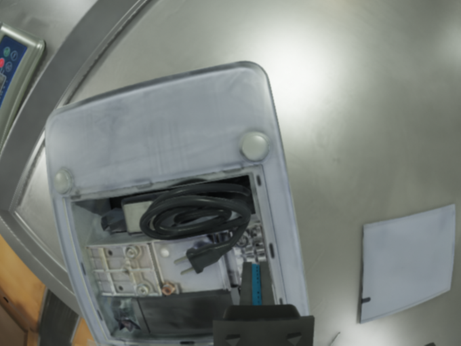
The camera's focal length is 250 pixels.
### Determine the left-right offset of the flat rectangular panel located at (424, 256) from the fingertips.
Right by 28.5 cm

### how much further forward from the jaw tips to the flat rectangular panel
13.9 cm

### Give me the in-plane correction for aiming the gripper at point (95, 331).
Left by 17.3 cm, down by 11.6 cm

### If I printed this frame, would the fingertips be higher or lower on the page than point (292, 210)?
Lower

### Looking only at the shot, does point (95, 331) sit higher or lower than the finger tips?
Lower

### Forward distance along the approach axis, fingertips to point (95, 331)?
1.0 cm

